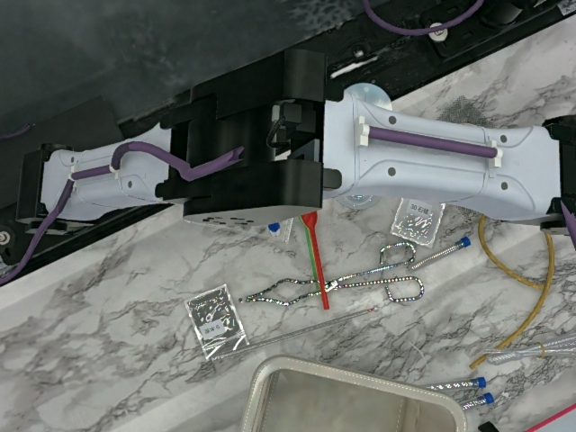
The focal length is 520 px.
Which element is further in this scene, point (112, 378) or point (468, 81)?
point (468, 81)

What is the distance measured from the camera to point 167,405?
2.089ft

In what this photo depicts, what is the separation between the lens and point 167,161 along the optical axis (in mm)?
350

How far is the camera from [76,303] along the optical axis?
2.134 feet

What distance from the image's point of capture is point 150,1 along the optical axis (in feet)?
2.32

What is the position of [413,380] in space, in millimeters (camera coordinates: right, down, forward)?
(157, 205, 649)

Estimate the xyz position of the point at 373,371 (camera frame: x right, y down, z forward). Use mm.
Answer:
(106, 194, 649)

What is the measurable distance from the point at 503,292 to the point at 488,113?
0.784 ft

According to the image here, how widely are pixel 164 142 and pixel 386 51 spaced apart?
43.8 centimetres

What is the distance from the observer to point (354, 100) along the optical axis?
306mm

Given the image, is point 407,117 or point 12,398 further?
point 12,398

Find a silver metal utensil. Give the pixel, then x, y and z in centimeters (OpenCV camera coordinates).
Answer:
(336, 285), at (6.1, 8.8, 65.6)

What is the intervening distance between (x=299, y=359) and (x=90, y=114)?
40.5cm

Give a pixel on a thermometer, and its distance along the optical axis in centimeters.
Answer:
(221, 355), 63.7 centimeters

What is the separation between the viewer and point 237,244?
0.67 metres

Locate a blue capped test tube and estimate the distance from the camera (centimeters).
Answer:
(418, 263), 65.9 centimeters

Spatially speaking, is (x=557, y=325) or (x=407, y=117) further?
(x=557, y=325)

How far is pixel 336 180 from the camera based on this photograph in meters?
0.29

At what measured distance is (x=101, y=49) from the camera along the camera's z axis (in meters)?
0.70

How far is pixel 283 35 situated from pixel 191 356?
1.443 feet

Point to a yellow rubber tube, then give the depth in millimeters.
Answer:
[550,274], 666 millimeters
